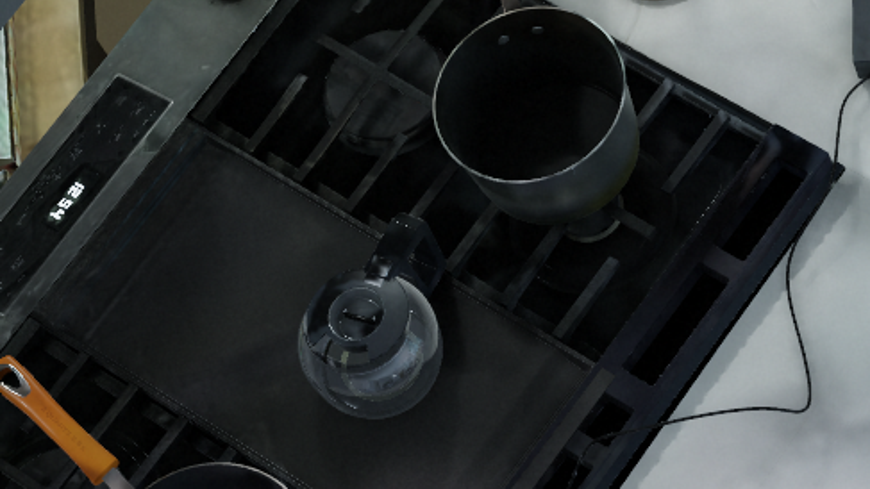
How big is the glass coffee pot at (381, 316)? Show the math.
Actual span ~ 12.2 cm
Edges: (340, 273), (437, 375)
Span in the image = sqrt((437 - 340)**2 + (375 - 273)**2) = 141 px
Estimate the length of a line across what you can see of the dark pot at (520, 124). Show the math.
Actual span ~ 14.9 cm
Edges: (432, 113), (569, 10)
Span in the image = sqrt((569 - 432)**2 + (113 - 10)**2) = 171 px
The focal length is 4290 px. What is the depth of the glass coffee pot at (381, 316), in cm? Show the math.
Distance from the camera = focal length * actual span / span in the image = 4290 * 12.2 / 141 = 371.2 cm
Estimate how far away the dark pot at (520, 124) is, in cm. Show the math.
Distance from the camera = focal length * actual span / span in the image = 4290 * 14.9 / 171 = 373.8 cm
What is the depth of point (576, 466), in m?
3.62
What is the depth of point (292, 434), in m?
3.71
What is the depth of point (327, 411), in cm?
371.8
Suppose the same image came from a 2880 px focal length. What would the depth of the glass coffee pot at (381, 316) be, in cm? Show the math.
Distance from the camera = focal length * actual span / span in the image = 2880 * 12.2 / 141 = 249.2 cm
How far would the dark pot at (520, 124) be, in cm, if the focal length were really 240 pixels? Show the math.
Distance from the camera = focal length * actual span / span in the image = 240 * 14.9 / 171 = 20.9 cm
